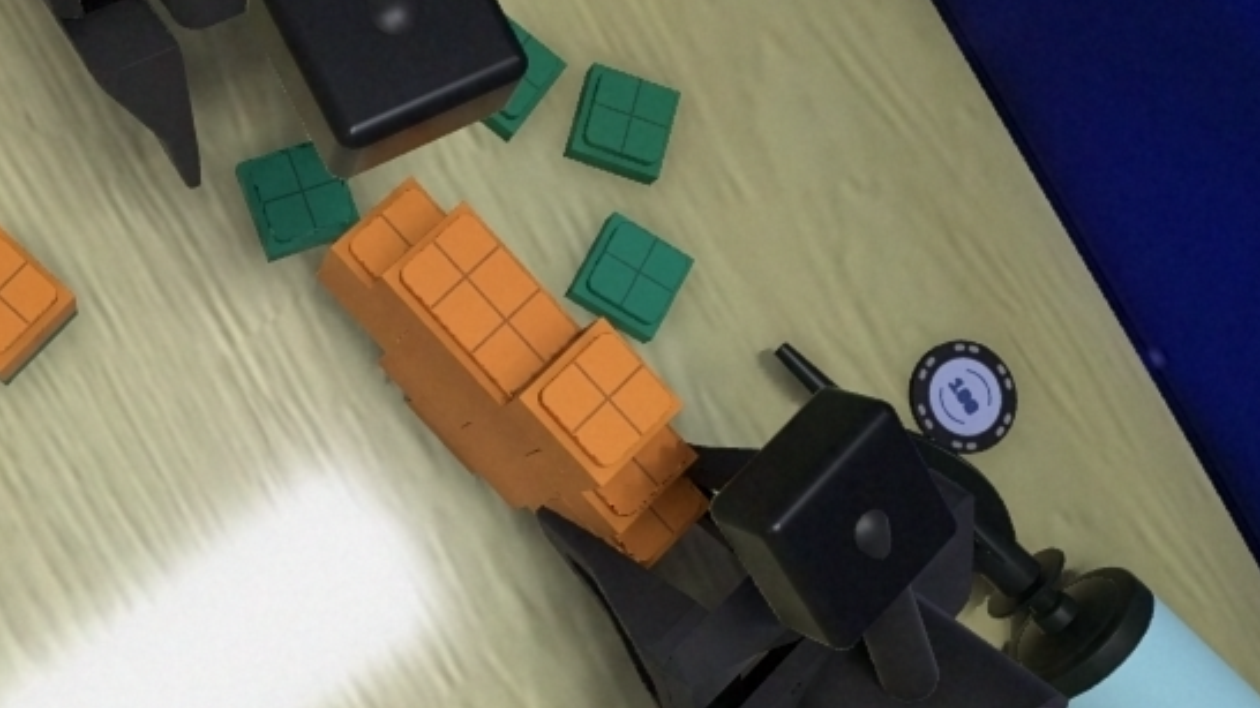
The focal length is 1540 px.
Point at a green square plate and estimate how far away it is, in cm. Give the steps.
Location: (640, 289)
Opposite edges: (587, 253), (672, 301)
Apparent span = √((672 − 587)² + (301 − 253)²) = 98 px
Physical span ≈ 3.2 cm
Depth = focal length × physical span ÷ apparent span = 1540 × 3.2 ÷ 98 = 50.3 cm
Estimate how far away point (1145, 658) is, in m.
0.482
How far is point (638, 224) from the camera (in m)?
0.523
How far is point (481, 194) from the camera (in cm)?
51.4
